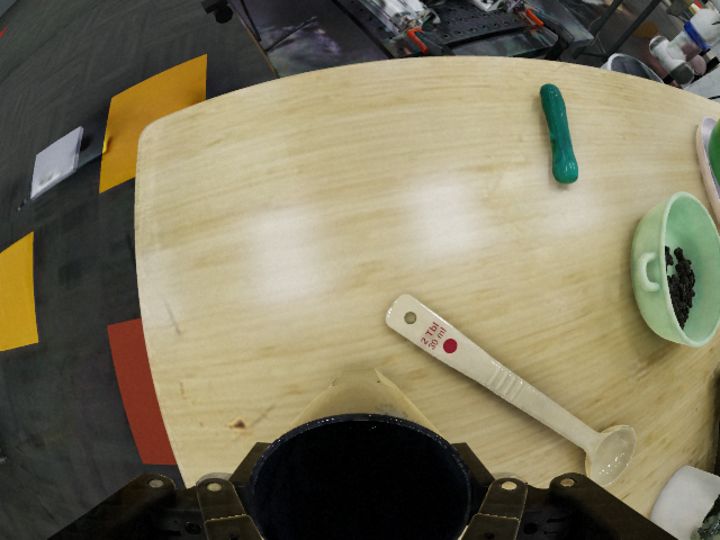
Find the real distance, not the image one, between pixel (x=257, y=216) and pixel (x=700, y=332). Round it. 46 centimetres
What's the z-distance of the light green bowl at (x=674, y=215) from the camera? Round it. 23 centimetres
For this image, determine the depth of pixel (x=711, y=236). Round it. 19 centimetres
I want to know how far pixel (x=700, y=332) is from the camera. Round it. 19 centimetres
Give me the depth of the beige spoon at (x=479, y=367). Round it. 21 centimetres
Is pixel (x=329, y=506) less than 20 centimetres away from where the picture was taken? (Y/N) Y
